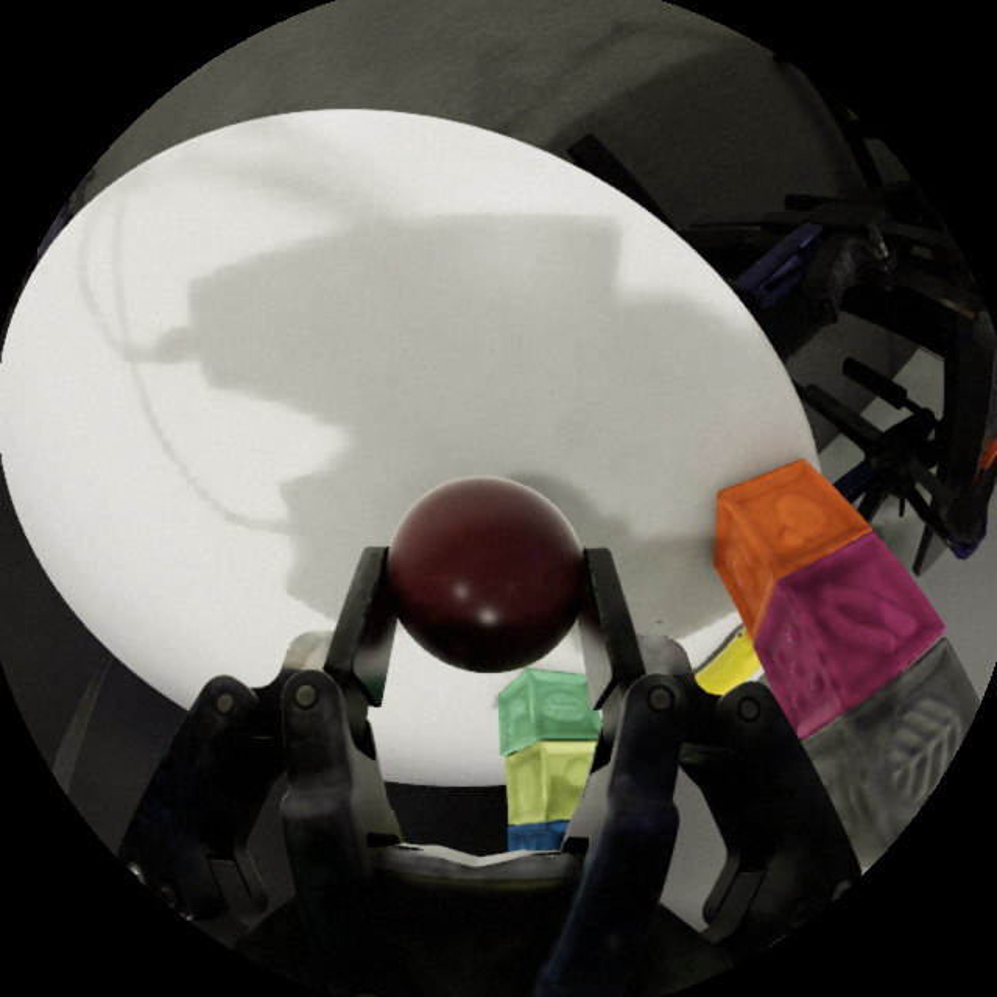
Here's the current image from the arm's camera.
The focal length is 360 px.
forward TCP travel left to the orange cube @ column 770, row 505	29 millimeters
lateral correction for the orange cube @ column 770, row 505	right
